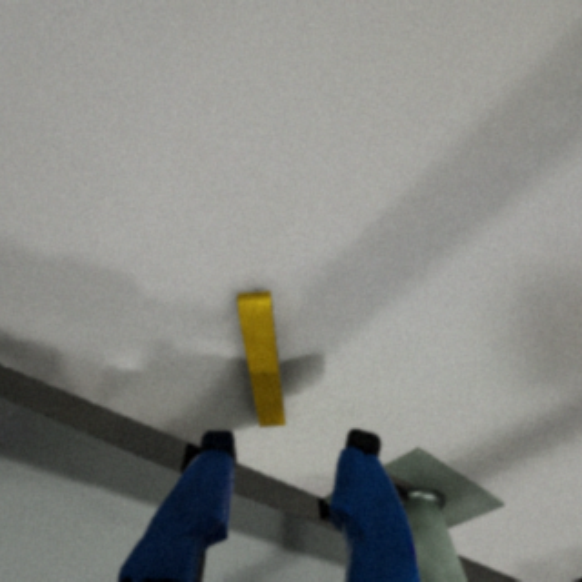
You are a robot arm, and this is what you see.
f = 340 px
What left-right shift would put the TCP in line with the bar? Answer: 1.0 centimeters left
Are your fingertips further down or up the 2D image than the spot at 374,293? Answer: down
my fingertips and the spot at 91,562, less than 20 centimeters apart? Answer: no
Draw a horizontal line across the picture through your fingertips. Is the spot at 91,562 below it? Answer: yes
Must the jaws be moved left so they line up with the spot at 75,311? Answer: yes
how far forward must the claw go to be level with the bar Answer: around 3.8 centimeters
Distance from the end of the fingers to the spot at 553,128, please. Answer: around 13.2 centimeters
